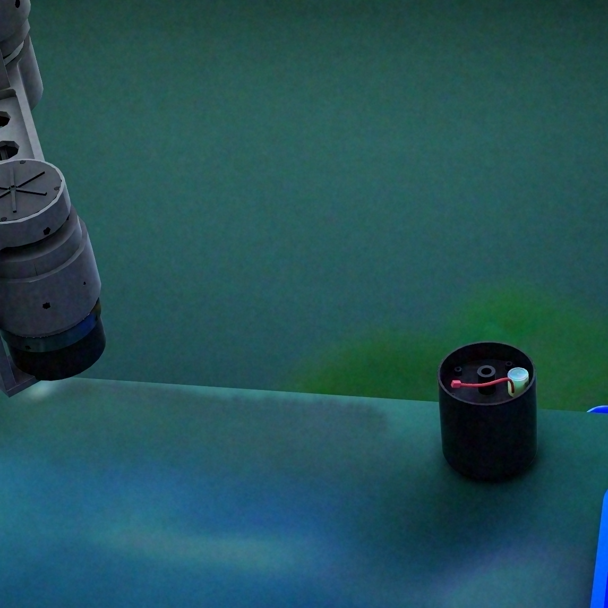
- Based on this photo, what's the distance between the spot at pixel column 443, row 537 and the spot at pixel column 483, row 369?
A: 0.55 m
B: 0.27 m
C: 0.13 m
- C
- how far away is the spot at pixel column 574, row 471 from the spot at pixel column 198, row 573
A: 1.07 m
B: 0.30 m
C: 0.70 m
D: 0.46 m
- B
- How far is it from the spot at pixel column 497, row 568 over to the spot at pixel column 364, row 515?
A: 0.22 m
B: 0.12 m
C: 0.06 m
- B
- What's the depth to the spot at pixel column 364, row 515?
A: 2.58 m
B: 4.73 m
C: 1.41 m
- C
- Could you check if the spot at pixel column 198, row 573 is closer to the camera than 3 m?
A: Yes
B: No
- A
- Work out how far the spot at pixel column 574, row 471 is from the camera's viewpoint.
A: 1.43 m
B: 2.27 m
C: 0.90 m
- A
